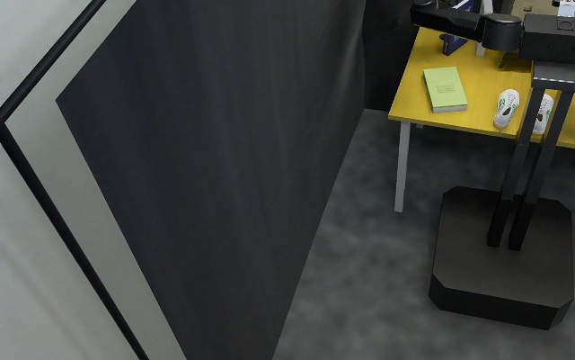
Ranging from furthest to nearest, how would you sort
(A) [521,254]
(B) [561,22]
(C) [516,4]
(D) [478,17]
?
(A) [521,254]
(C) [516,4]
(D) [478,17]
(B) [561,22]

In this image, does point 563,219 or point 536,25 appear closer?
point 536,25

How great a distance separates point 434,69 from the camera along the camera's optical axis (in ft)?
9.426

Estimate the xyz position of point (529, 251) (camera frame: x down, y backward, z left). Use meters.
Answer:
(0.330, -2.799, -1.118)

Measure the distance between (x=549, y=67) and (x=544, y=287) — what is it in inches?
41.79

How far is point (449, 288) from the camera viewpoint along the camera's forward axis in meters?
2.714

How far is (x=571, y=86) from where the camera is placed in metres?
2.054

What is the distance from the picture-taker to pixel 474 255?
9.227 feet

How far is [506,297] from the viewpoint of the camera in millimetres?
2659

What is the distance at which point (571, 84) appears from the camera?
2046mm

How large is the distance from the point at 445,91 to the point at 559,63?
699 millimetres

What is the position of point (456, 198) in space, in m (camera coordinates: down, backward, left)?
(0.092, -3.034, -0.848)

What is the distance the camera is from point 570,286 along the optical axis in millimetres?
2665

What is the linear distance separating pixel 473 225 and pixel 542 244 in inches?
12.36

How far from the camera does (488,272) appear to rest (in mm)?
2748

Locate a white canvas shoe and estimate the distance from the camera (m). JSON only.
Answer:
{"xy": [509, 106], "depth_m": 2.657}

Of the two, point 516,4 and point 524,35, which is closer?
point 524,35

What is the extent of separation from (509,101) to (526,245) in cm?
67.8

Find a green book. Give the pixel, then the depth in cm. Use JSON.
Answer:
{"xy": [441, 85], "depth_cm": 279.5}
